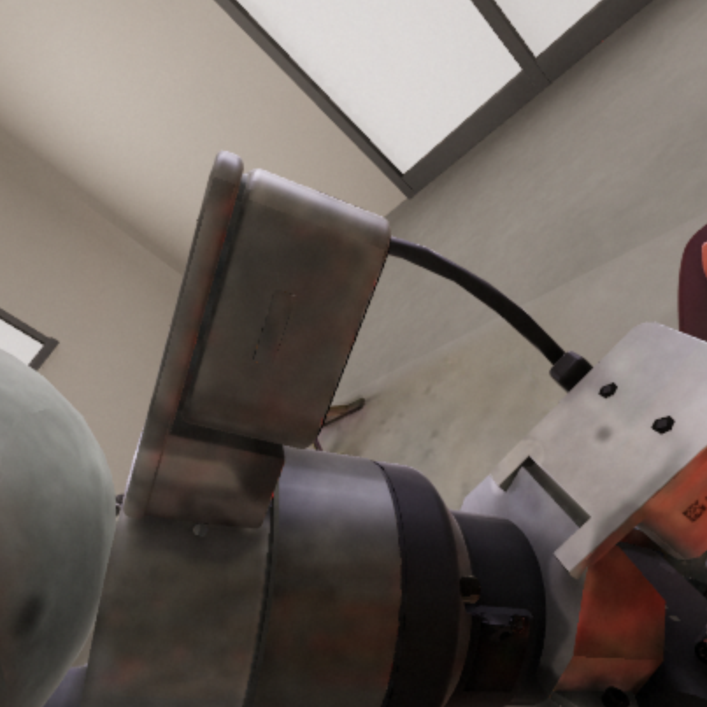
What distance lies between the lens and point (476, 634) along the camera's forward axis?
0.110 meters

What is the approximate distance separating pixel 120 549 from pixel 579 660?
97mm

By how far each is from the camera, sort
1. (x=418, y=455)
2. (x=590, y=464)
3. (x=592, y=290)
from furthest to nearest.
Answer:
(x=418, y=455)
(x=592, y=290)
(x=590, y=464)

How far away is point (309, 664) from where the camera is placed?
0.301ft

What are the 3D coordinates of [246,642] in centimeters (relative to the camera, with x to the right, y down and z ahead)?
(-1.8, 5.0, 8.7)

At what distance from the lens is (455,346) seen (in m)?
1.458

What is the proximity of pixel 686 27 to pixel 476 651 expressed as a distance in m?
1.939

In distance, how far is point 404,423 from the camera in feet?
4.631

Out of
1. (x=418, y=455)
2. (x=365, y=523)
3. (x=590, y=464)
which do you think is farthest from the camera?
(x=418, y=455)

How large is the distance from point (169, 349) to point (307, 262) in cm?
2.5

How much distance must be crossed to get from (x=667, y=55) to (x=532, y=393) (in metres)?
1.099

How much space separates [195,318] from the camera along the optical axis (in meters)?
0.081

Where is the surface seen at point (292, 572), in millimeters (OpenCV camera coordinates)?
(-11, 41, 95)

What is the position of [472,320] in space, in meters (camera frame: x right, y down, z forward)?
(0.327, -0.074, 1.474)

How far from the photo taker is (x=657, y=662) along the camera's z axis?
0.115 meters

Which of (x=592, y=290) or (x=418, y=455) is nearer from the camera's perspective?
(x=592, y=290)

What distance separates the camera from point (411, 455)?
1294 millimetres

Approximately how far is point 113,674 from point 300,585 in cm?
3.3

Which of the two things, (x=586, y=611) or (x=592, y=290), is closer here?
(x=586, y=611)

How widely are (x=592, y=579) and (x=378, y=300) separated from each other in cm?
203.5

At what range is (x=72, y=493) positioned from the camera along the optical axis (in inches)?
4.03

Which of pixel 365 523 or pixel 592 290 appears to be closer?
pixel 365 523

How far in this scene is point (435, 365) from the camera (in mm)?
1474
